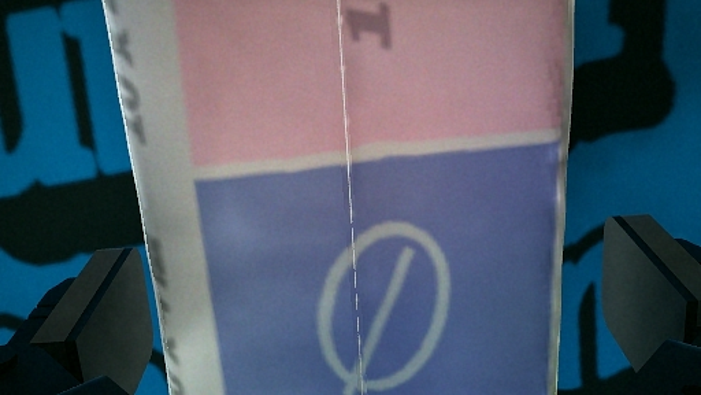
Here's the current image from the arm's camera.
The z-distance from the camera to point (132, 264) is 14.4 cm.
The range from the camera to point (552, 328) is 14.5 cm.
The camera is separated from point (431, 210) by 13.8 cm.
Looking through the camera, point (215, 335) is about 14.5 cm away.
